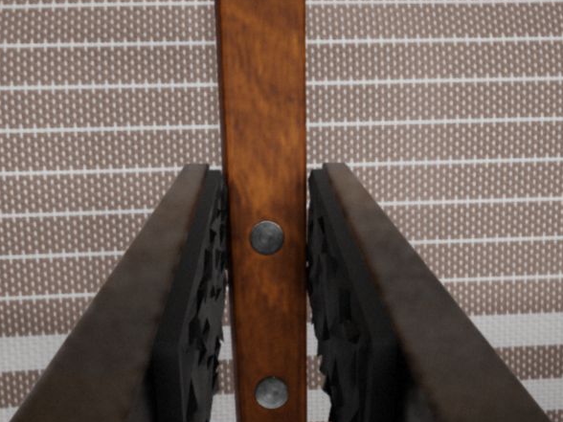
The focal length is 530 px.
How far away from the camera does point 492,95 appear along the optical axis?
6.61 inches

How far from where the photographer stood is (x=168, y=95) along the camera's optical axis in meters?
0.163

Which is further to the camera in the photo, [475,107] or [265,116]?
[475,107]

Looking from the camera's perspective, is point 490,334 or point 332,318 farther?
point 490,334

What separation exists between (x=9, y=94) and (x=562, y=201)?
0.577ft

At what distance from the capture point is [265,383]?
0.092 m

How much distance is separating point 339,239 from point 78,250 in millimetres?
126

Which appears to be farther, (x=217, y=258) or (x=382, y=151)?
(x=382, y=151)

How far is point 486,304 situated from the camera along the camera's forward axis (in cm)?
17.5

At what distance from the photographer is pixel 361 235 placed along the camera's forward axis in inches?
2.36

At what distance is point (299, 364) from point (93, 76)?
11.4 cm

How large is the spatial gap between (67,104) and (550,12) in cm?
15.4

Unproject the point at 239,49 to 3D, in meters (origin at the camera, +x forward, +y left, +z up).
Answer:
(0.087, 0.007, 0.026)

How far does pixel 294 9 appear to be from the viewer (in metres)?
0.087

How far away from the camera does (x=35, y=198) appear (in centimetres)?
16.3

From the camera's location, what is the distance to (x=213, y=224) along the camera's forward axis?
70 mm

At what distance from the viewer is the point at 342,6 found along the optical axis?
167mm

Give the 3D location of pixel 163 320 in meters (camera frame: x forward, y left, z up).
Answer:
(0.044, 0.010, -0.009)

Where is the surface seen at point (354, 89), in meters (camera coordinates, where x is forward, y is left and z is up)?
(0.166, -0.023, 0.038)

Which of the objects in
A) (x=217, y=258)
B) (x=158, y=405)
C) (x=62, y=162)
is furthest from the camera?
(x=62, y=162)

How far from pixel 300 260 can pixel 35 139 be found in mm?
109

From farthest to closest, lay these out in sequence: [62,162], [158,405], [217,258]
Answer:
[62,162]
[217,258]
[158,405]
